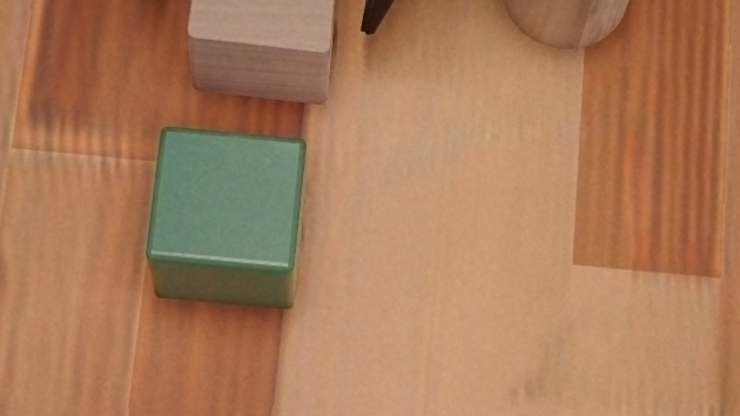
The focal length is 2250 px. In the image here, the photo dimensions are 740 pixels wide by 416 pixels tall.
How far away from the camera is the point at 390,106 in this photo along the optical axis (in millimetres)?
486

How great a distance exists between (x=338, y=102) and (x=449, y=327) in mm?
55

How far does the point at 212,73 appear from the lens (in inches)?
18.69

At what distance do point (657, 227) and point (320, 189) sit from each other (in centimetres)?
7.2

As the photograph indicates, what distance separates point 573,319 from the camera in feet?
1.551

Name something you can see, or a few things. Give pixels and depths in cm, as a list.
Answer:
- green cube [257, 203]: 44.8 cm
- plain wooden cube [236, 26]: 45.8 cm

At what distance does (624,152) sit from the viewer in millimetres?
485

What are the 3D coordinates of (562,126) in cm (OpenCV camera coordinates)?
(4.2, -1.8, 48.7)

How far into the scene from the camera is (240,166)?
1.477ft

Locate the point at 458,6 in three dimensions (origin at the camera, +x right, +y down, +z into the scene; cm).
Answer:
(2.0, -4.4, 49.5)

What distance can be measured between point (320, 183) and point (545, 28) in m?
0.059

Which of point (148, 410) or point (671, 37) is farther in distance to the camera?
point (671, 37)

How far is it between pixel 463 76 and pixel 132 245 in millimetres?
81

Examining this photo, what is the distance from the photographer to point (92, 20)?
490 mm

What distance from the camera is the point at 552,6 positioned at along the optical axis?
47.3 cm

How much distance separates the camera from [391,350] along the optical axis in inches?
18.46
